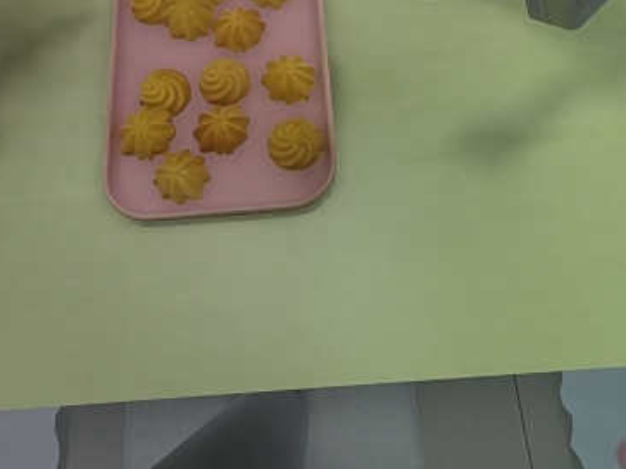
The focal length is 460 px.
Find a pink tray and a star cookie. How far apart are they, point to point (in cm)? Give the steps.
Pink tray: at (256, 187), depth: about 33.6 cm
Star cookie: at (219, 123), depth: about 33.6 cm
Gap across the image: about 5.4 cm
Depth gap = 33.6 - 33.6 = 0.0 cm
Distance = sqrt(gap across the image^2 + depth gap^2) = sqrt(5.4^2 + 0.0^2) = 5.4 cm
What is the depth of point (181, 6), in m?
0.364
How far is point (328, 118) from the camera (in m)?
0.340
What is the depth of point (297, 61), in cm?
35.2
